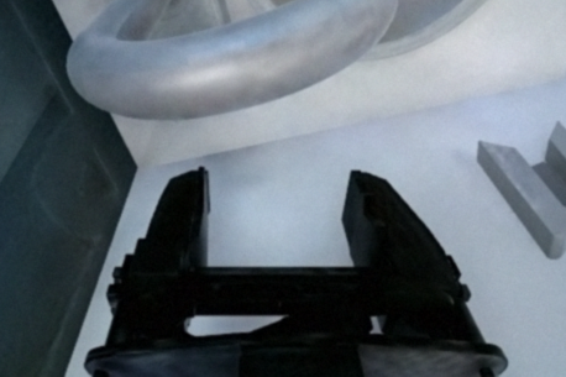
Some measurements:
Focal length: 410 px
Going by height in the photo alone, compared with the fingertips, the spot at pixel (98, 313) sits lower.
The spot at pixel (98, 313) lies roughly 11.9 centimeters from the fingertips.
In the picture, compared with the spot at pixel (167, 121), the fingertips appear lower.
